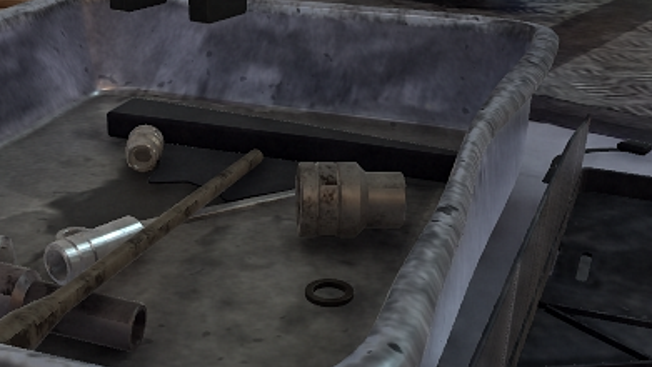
Report the longest visible dimension of the stained metal socket at <346, 211>. A rough figure will do.

5 cm

Does the stained metal socket at <346, 211> have a width larger than 1 cm?

Yes

What's the depth of the long rusty rod in this frame? A rough figure will do.

25 cm

Now find how far the long rusty rod at <5, 332> is from the stained metal socket at <346, 211>. A rough figure will do.

16 cm

Quick one: the small washer or the small metal socket at <139, 154>, which is farther out from the camera?

The small metal socket

